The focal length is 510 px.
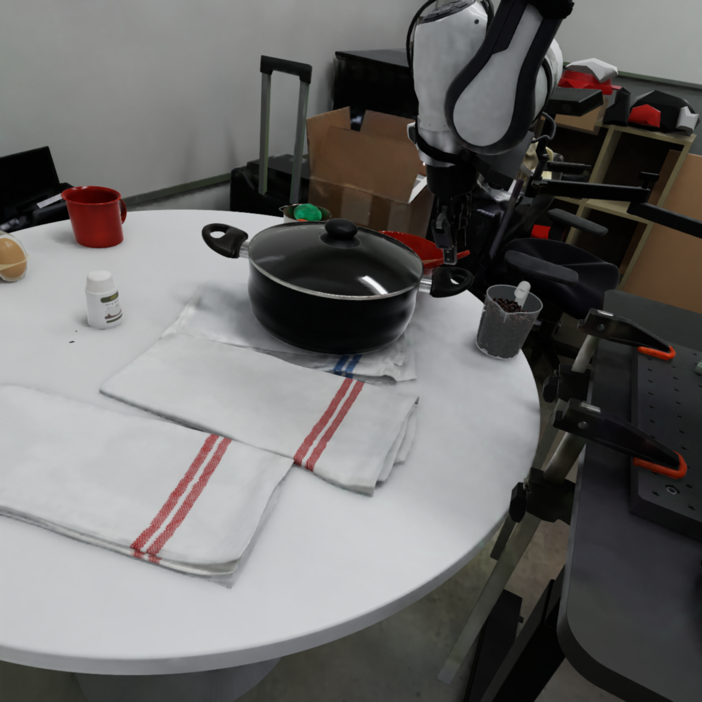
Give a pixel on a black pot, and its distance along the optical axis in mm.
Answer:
(362, 332), 651 mm

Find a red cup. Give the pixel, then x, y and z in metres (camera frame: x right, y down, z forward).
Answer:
[89,214], at (-0.426, -0.222, 0.832)

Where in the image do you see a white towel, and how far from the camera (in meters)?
[117, 465], 0.489 meters

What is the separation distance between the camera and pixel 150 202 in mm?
1572

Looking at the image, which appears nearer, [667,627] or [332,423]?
[667,627]

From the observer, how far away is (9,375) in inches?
22.93

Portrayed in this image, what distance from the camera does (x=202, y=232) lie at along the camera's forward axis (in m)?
0.70

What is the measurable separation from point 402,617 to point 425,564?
0.78 metres

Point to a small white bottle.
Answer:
[102,282]

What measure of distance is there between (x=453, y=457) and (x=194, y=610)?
0.31m

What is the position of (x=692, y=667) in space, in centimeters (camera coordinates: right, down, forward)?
(20.0, 18.6, 29.9)

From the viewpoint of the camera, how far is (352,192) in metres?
1.22

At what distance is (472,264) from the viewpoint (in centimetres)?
181.7

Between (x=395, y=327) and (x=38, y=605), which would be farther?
(x=395, y=327)

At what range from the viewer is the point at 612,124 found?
2.22 metres

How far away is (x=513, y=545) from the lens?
0.52 metres

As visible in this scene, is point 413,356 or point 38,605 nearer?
point 38,605

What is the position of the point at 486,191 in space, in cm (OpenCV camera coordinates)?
(58.7, -69.4, 221.6)

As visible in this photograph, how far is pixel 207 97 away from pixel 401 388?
1.34 m

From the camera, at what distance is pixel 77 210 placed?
82.9cm

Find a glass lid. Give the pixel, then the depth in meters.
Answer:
(363, 255), 0.672 meters

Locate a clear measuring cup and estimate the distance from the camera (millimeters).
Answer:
[505, 344], 733 millimeters

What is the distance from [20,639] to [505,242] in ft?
5.23
